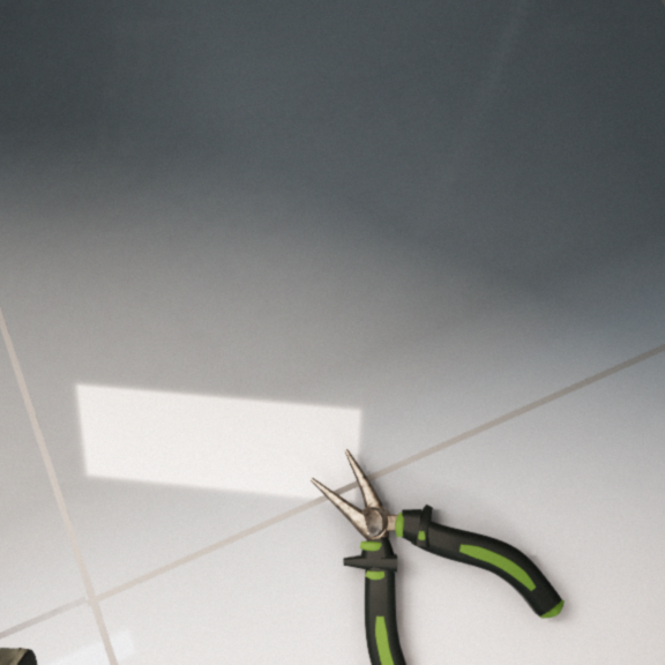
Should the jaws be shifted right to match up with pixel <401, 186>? yep
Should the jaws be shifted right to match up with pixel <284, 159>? nope
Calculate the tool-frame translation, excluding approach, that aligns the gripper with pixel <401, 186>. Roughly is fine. Move 3 cm right and 2 cm down.
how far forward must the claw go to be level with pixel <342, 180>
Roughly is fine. Around 30 cm to go.
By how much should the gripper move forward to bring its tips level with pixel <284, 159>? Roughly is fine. 31 cm.
